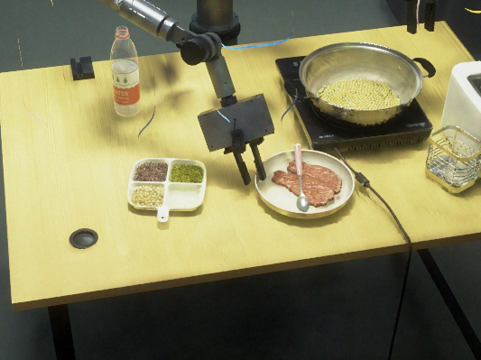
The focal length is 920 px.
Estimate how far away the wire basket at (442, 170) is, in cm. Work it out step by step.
Actual size: about 13.6 cm
Edge pixels: (447, 189), (459, 128)
Size in pixels = sqrt((459 - 447)^2 + (189 - 128)^2) = 62 px
Depth = focal length * actual size / size in pixels = 920 * 13.6 / 62 = 201.8 cm
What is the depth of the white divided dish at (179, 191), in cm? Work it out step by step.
Actual size: about 16.6 cm
Edge pixels: (127, 189), (204, 189)
Size in pixels = 204 - 127 = 77 px
Depth = focal length * actual size / size in pixels = 920 * 16.6 / 77 = 198.3 cm
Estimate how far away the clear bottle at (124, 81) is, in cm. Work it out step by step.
Actual size: about 22.2 cm
Edge pixels: (121, 26), (127, 116)
Size in pixels = sqrt((127 - 121)^2 + (116 - 26)^2) = 90 px
Depth = focal length * actual size / size in pixels = 920 * 22.2 / 90 = 226.9 cm
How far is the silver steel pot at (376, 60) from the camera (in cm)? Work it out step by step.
Actual size: about 27.3 cm
Edge pixels: (300, 65), (412, 100)
Size in pixels = sqrt((412 - 300)^2 + (100 - 65)^2) = 117 px
Depth = focal length * actual size / size in pixels = 920 * 27.3 / 117 = 214.7 cm
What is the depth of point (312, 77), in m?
2.177
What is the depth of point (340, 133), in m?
2.057
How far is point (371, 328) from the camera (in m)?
2.642
